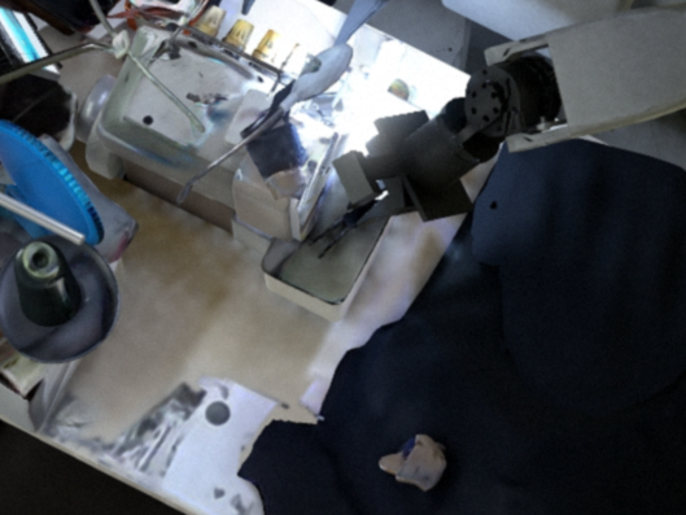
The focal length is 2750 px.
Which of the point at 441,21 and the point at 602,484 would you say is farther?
the point at 441,21

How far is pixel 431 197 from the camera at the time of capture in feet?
7.949

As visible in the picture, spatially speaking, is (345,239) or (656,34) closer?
(656,34)

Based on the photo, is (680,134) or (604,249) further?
(680,134)

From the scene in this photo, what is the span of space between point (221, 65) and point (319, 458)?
384mm

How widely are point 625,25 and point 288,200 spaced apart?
335mm

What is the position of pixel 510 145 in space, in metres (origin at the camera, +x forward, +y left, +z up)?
(2.355, -0.143, 0.096)

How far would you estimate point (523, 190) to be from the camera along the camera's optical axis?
2583 millimetres

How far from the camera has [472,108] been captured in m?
2.345

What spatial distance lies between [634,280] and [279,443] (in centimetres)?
36.4

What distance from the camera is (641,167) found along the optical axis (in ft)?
8.524

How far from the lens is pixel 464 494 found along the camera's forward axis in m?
2.521

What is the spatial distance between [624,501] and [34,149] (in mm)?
643

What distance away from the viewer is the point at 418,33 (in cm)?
317.8

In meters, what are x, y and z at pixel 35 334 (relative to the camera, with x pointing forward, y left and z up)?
(2.315, 0.259, -0.064)

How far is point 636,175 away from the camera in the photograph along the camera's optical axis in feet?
8.501

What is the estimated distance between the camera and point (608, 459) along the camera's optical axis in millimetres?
2518
